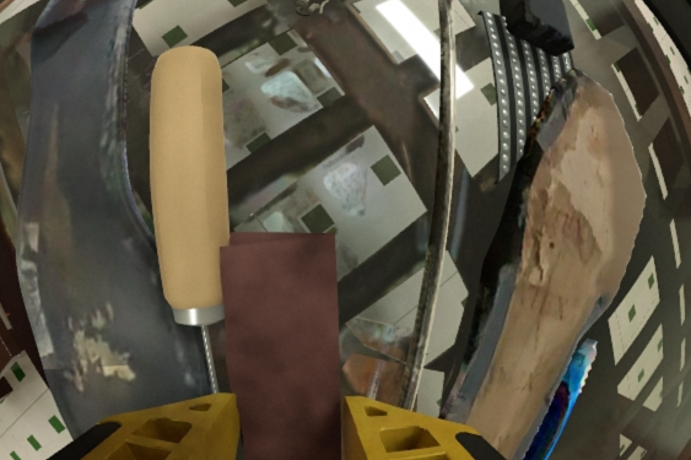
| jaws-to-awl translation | left 0.9 inches, up 2.2 inches, forward 0.6 inches |
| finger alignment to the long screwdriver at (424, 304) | right 1.7 inches, up 0.8 inches |
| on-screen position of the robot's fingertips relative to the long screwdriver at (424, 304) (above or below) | below |
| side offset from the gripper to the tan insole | right 3.5 inches |
